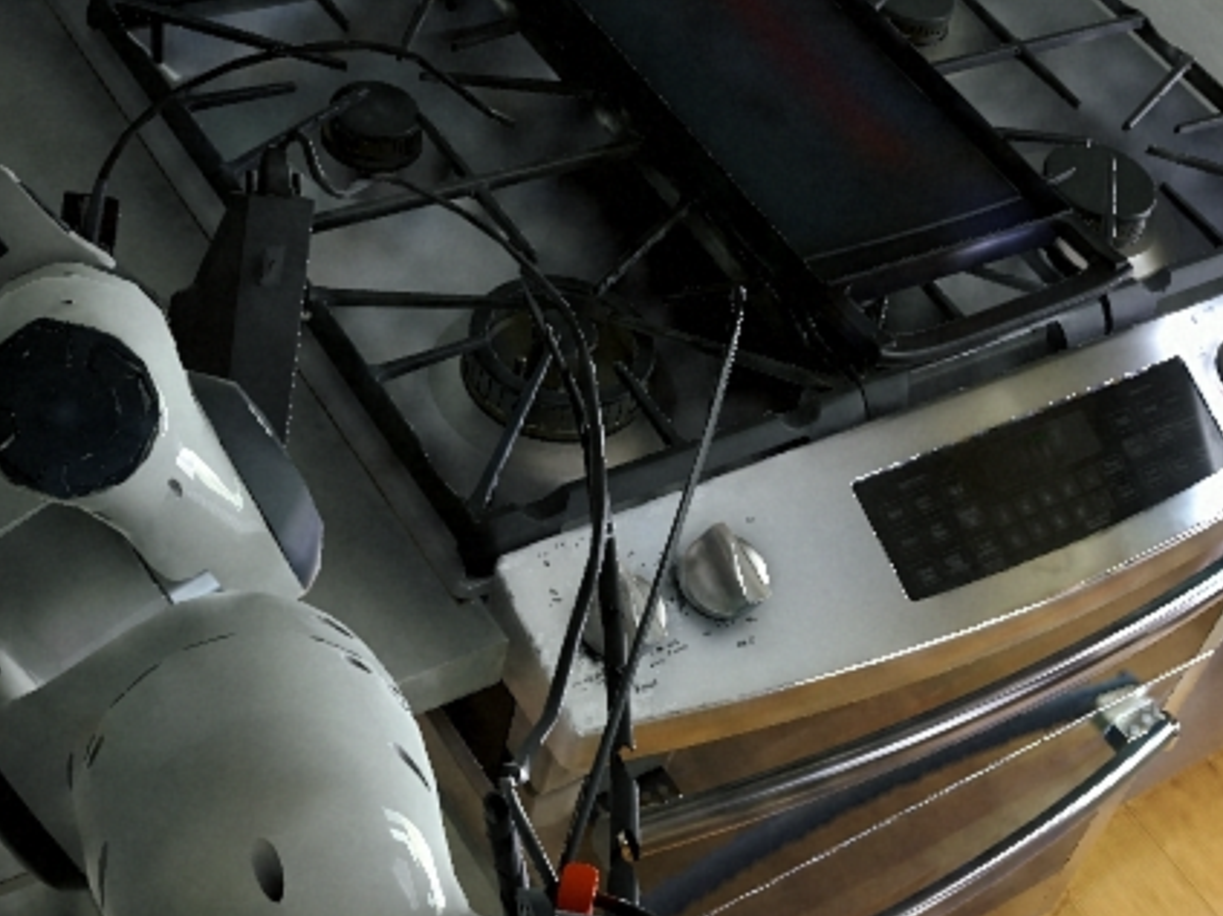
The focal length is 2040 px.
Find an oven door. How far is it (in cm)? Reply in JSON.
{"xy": [996, 865], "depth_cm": 164.6}
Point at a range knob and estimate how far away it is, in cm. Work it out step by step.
Pixel: (709, 564)
Endpoints: (691, 544), (754, 608)
Apparent span = √((754 - 691)² + (608 - 544)²) = 90 px
Physical span ≈ 5.3 cm
Depth = focal length × physical span / apparent span = 2040 × 5.3 / 90 = 120.1 cm
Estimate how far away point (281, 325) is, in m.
1.002
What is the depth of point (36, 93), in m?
1.322
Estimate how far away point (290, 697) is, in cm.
62.2
